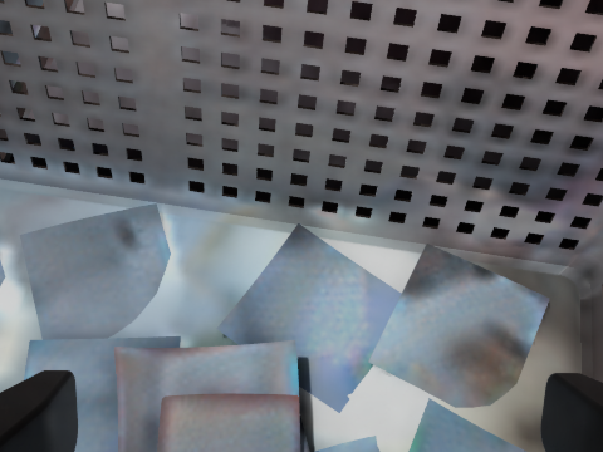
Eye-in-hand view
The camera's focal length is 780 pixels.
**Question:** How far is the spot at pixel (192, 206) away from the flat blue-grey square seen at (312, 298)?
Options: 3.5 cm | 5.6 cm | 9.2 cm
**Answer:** 5.6 cm

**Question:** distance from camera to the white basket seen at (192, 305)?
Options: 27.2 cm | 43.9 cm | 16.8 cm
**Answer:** 27.2 cm

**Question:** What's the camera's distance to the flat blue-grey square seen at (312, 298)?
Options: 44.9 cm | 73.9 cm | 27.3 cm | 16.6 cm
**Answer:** 27.3 cm

